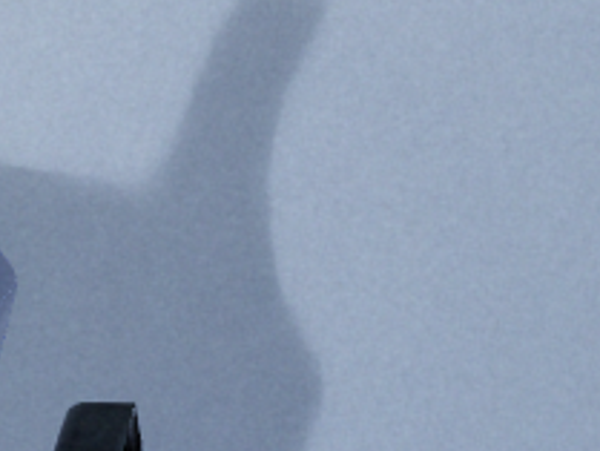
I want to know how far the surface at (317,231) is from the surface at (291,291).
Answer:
0.5 inches
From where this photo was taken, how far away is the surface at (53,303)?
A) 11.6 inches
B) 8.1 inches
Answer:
A
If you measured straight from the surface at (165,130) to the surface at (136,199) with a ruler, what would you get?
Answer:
0.5 inches
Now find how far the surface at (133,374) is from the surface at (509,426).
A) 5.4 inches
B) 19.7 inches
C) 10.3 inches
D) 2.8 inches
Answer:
D
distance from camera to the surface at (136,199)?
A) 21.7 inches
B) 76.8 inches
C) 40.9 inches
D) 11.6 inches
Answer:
D
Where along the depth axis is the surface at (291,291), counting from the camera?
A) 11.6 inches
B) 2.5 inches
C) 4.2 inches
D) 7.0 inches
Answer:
A
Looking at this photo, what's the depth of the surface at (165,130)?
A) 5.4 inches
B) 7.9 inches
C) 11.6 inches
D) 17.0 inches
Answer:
C
